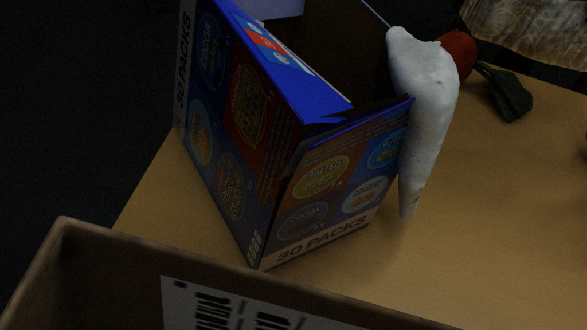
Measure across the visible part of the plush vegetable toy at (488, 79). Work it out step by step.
True size ≈ 18.1 cm
Edges: (440, 36), (526, 112)
Apparent size = √((526 − 440)² + (112 − 36)²) = 115 px
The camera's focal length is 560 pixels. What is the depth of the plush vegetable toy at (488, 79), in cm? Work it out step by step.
Distance from the camera = focal length × true size ÷ apparent size = 560 × 18.1 ÷ 115 = 88.1 cm
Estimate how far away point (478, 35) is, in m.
0.638
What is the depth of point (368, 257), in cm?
64.9
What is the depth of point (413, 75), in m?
0.494
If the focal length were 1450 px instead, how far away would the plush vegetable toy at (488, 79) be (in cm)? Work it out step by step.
Distance from the camera = focal length × true size ÷ apparent size = 1450 × 18.1 ÷ 115 = 228.2 cm
